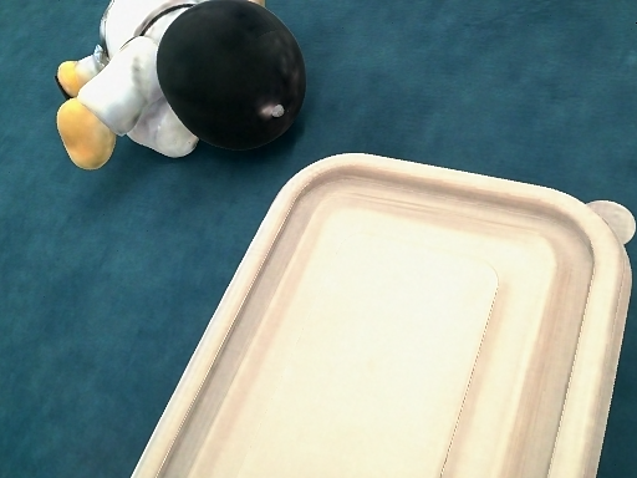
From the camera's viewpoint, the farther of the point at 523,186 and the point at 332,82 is the point at 332,82.
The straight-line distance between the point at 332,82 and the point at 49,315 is 205 mm.
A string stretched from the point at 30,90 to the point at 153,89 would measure 178 mm.
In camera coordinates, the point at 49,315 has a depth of 303 mm.
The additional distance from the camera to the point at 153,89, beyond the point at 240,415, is 121 mm.
